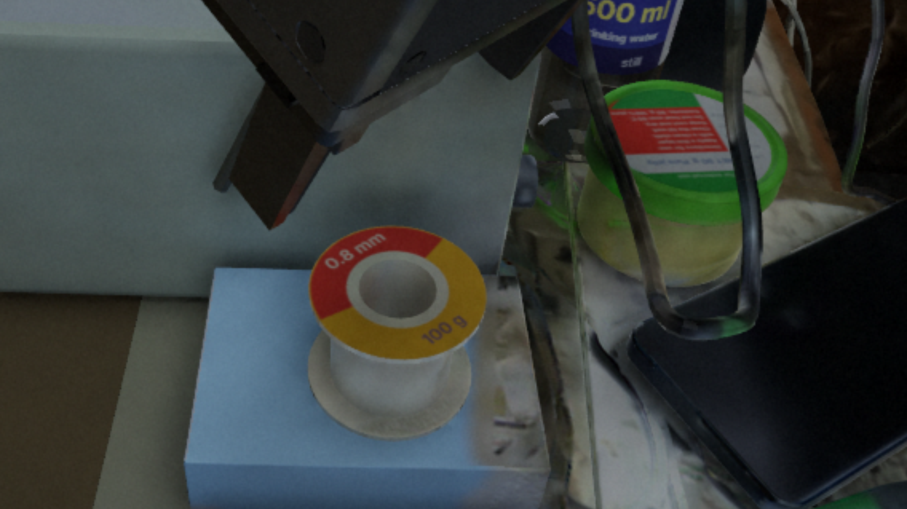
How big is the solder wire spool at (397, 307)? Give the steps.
Physical span ≈ 6.2 cm
Edge pixels: (397, 226), (397, 441)
Apparent span = 441 - 226 = 215 px
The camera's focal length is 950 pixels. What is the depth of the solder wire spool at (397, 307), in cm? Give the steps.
Distance from the camera = focal length × physical span / apparent span = 950 × 6.2 / 215 = 27.4 cm
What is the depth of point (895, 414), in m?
0.30
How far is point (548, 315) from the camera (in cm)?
34.5
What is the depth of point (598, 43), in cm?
37.9
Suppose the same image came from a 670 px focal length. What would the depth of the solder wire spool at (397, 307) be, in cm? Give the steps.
Distance from the camera = focal length × physical span / apparent span = 670 × 6.2 / 215 = 19.3 cm
